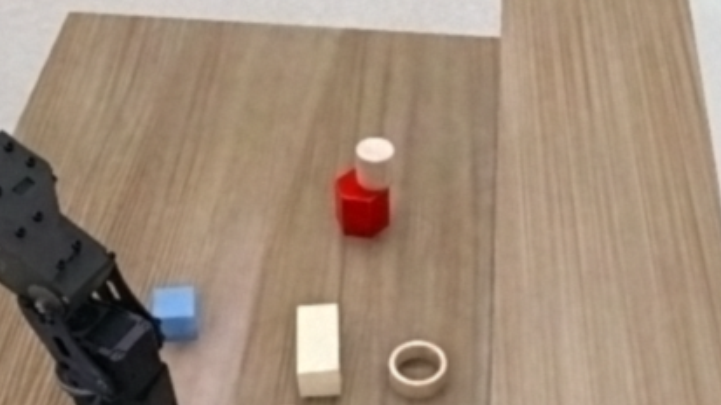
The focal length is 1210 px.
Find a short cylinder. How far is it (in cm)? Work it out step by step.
Location: (370, 152)
Edge pixels: (375, 137), (375, 189)
Size in pixels = 189 − 137 = 52 px
Actual size ≈ 3.9 cm
Depth = focal length × actual size / size in pixels = 1210 × 3.9 / 52 = 90.8 cm
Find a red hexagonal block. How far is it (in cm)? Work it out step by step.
Location: (351, 213)
Edge pixels: (335, 203), (389, 203)
Size in pixels = 389 − 335 = 54 px
Actual size ≈ 4.1 cm
Depth = focal length × actual size / size in pixels = 1210 × 4.1 / 54 = 91.9 cm
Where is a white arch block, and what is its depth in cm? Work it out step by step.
Location: (320, 343)
Edge pixels: (317, 305), (319, 395)
Size in pixels = √((319 − 317)² + (395 − 305)²) = 90 px
Actual size ≈ 6.6 cm
Depth = focal length × actual size / size in pixels = 1210 × 6.6 / 90 = 88.7 cm
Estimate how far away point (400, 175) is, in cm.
100.2
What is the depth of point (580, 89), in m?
0.886
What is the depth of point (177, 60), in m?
1.090
